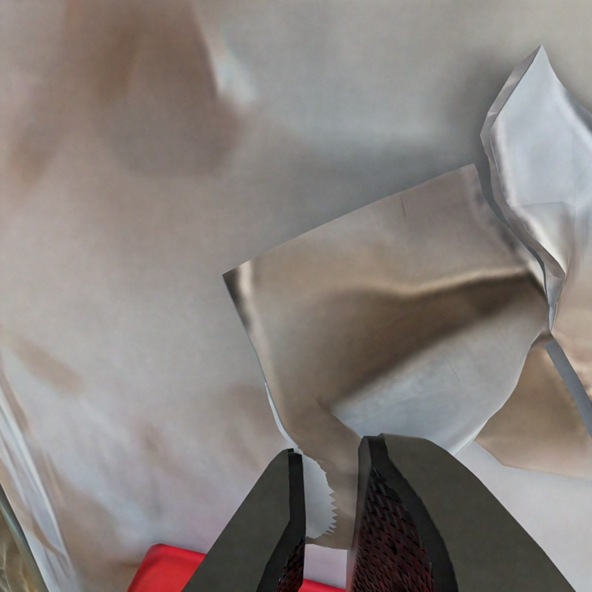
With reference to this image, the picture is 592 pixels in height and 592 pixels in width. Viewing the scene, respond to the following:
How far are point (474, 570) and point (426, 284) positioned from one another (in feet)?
0.205

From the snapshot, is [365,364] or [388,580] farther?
[365,364]

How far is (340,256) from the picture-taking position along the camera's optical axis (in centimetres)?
10.4

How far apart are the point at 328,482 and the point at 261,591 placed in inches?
0.88

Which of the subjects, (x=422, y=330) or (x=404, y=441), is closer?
(x=404, y=441)

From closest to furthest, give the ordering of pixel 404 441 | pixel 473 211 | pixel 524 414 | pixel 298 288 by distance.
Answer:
pixel 404 441 → pixel 298 288 → pixel 473 211 → pixel 524 414

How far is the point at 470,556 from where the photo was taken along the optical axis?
0.066 m

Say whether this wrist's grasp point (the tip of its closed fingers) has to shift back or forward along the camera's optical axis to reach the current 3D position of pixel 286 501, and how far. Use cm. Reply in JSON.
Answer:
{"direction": "back", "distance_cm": 2.0}

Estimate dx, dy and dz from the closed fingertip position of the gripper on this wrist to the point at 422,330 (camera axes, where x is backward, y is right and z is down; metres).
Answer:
(-0.008, 0.020, -0.022)

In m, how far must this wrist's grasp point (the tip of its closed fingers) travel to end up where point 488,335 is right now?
0.041

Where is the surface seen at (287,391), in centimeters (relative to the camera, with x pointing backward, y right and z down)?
(-9.9, -0.1, 1.7)

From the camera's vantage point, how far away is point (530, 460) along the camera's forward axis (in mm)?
171

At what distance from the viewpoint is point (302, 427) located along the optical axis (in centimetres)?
9.8

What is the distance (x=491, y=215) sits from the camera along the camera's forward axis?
12.8 centimetres

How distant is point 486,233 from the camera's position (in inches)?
4.96

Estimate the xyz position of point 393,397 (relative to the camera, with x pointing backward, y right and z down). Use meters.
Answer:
(-0.109, 0.019, 0.019)

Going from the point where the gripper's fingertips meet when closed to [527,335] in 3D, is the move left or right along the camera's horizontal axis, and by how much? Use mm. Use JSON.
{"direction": "right", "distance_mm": 46}

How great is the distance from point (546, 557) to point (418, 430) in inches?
1.95

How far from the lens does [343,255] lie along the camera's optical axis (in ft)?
0.342

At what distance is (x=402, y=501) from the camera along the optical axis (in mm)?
71

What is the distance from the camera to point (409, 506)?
0.231 ft

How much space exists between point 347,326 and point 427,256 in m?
0.025

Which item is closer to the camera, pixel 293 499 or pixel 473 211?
pixel 293 499

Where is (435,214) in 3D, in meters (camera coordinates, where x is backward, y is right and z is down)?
(-0.119, 0.029, -0.017)

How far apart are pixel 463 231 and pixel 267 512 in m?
0.071

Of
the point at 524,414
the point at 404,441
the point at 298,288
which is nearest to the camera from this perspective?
the point at 404,441

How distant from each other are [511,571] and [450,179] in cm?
7.9
